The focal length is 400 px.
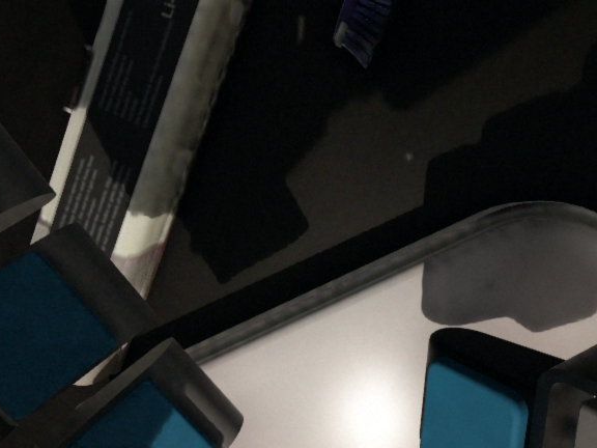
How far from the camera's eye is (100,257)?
81 millimetres

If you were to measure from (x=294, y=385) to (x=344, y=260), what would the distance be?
0.162ft

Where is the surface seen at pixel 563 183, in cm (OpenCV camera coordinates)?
(9.2, -1.4, 13.0)

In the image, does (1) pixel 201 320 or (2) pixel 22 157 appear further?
(1) pixel 201 320

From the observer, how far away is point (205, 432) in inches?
3.26

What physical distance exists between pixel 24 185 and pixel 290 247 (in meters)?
0.096

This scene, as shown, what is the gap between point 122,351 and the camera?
17.6cm

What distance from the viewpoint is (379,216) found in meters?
0.148

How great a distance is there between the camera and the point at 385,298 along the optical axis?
117 mm

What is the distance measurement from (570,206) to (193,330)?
14.7 centimetres

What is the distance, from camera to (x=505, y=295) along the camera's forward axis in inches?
4.28

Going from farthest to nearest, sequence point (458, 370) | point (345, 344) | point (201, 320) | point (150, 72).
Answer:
point (201, 320)
point (150, 72)
point (345, 344)
point (458, 370)

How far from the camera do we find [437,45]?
0.456ft

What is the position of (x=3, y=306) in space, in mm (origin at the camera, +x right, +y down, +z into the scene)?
(-48, 14, 70)

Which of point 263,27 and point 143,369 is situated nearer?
point 143,369

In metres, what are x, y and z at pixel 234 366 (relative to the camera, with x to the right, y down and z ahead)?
(-0.020, 0.046, 0.129)

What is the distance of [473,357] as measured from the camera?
7.0cm

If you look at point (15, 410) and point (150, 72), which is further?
point (150, 72)

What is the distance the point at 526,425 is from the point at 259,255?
11.6 centimetres

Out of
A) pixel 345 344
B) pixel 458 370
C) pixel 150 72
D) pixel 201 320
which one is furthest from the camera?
pixel 201 320

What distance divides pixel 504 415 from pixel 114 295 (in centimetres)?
7.2

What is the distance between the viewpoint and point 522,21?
131mm

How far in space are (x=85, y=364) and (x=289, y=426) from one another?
0.242 feet
